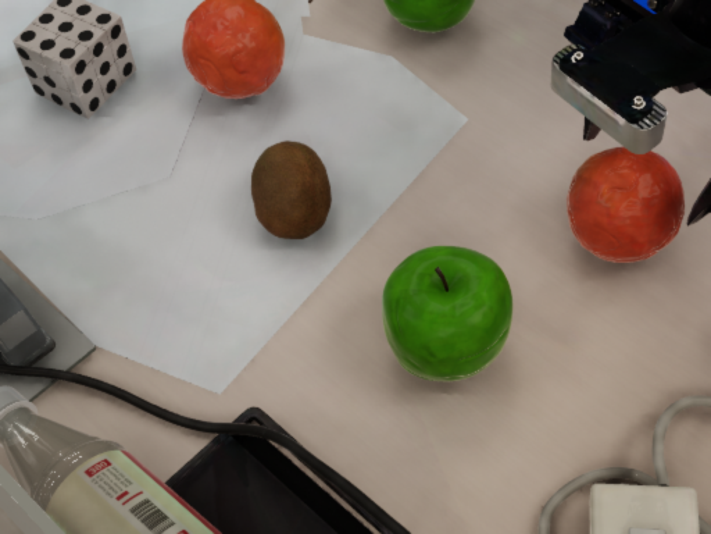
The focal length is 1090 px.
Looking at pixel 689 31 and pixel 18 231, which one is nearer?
pixel 689 31

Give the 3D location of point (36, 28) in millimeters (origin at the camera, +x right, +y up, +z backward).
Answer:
(-239, 179, -820)

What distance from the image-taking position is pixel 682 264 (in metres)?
0.74

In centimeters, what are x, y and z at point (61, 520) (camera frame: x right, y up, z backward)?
(-15.9, -13.7, -59.1)

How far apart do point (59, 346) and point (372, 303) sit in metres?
0.21

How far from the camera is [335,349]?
712 millimetres

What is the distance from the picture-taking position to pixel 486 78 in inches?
33.42

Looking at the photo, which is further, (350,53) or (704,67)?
(350,53)

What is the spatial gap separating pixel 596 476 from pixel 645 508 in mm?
56

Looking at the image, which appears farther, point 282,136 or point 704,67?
point 282,136

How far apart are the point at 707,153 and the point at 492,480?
0.31 meters

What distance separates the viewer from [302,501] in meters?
0.64

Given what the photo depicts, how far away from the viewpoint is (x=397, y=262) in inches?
29.56

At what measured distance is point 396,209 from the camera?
0.78 m

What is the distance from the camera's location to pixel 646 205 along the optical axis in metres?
0.68

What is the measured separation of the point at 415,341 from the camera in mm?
645
